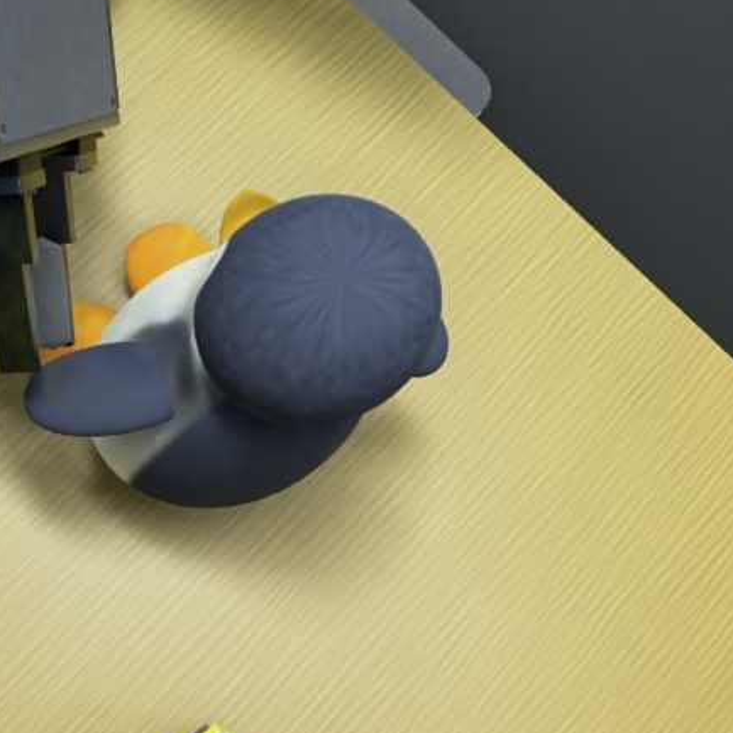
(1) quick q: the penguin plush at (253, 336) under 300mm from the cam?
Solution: nope
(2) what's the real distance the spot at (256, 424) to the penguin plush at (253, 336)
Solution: That's roughly 63mm.
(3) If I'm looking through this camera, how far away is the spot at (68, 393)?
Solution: 596mm from the camera.
